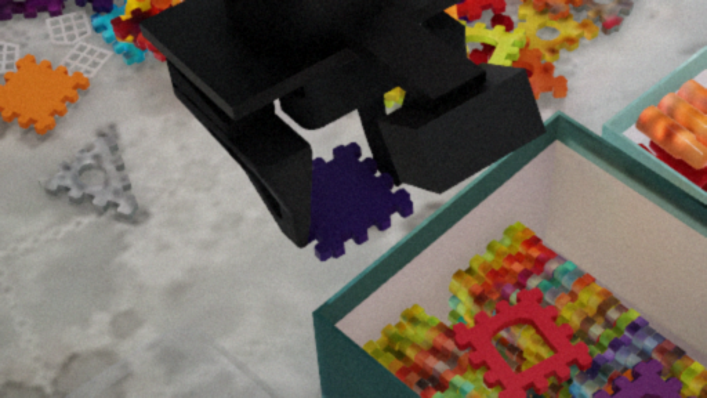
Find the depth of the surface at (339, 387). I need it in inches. 22.5 inches.
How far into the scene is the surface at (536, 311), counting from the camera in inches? 23.2 inches.
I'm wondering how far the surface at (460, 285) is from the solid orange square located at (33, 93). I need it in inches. 11.4 inches.
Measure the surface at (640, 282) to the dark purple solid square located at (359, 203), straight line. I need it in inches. 6.8 inches.
